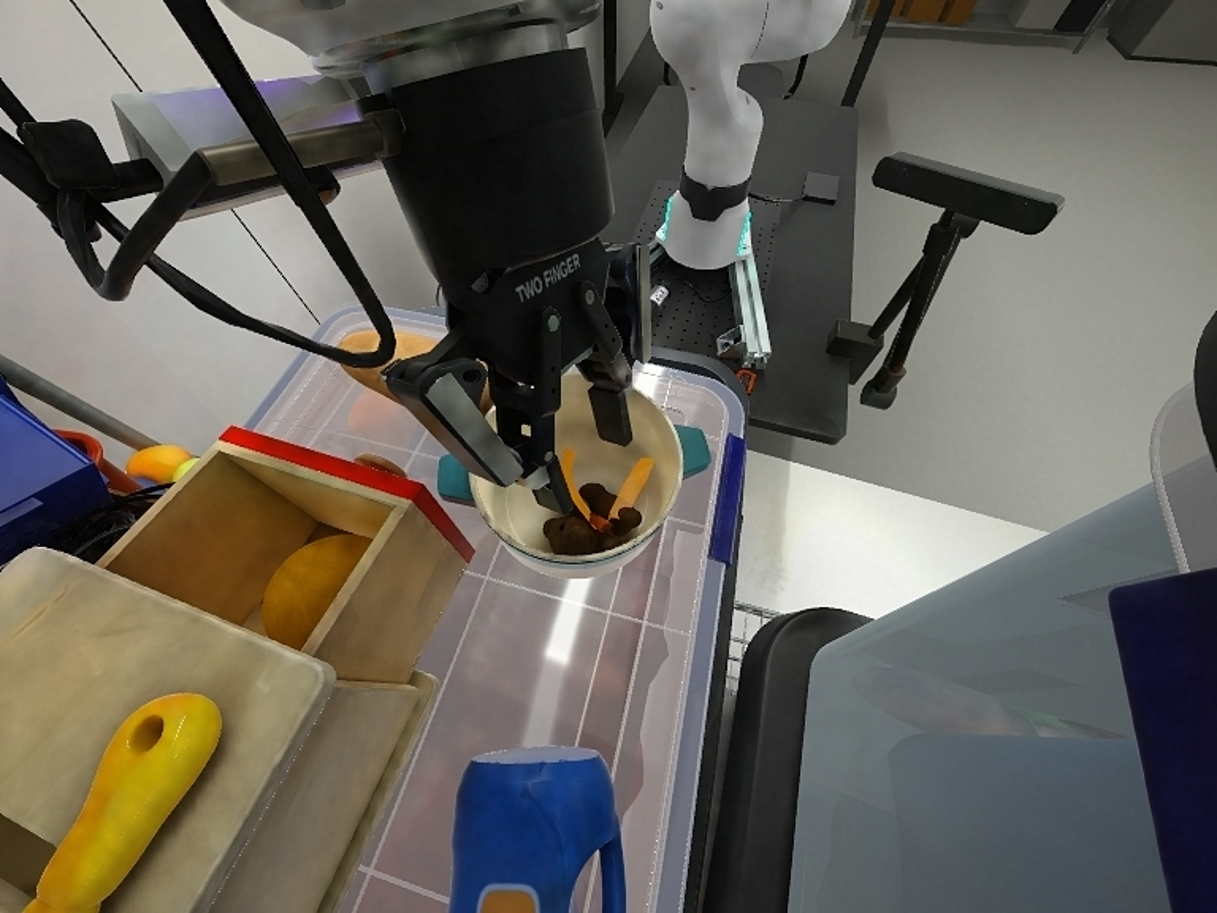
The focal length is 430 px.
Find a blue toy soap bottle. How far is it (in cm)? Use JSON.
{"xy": [536, 858], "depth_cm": 16.9}
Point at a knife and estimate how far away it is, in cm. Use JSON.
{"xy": [160, 769], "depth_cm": 12.1}
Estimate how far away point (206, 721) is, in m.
0.13
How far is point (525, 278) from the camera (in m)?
0.16
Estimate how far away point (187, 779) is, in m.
0.12
